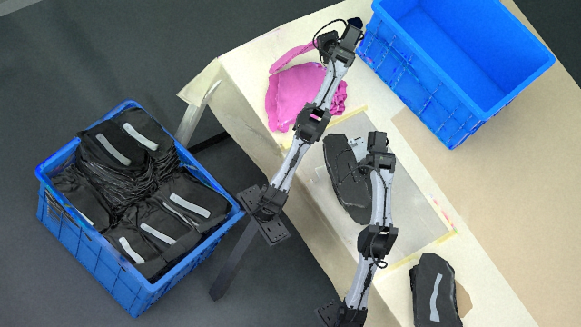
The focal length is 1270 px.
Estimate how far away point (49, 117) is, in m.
4.978
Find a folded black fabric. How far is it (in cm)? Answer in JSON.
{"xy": [116, 155], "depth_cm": 454.6}
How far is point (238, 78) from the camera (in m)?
4.406
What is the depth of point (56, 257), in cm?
472.8
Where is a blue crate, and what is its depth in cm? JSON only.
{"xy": [443, 85], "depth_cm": 431.3}
